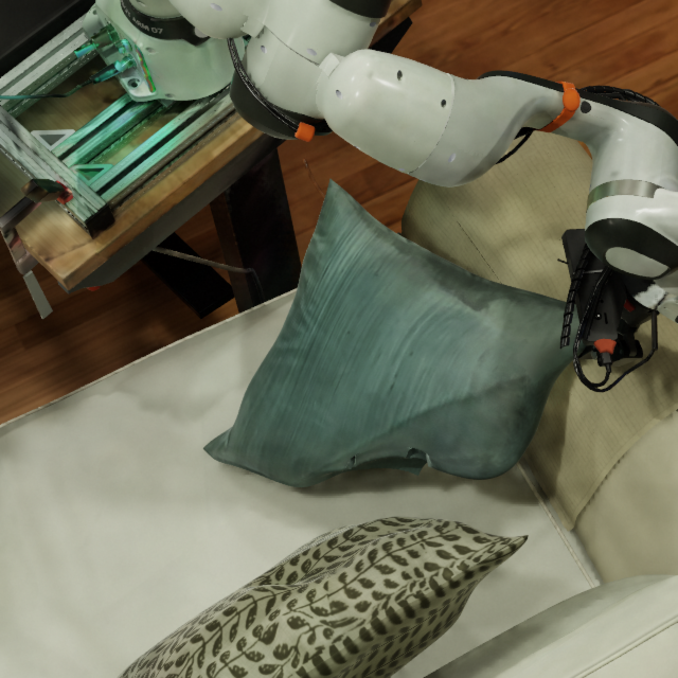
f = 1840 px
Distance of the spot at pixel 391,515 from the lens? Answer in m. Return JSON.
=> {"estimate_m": 2.34}
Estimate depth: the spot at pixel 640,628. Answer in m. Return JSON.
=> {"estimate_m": 1.83}
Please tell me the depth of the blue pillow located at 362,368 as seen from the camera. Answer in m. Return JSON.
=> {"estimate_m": 2.20}
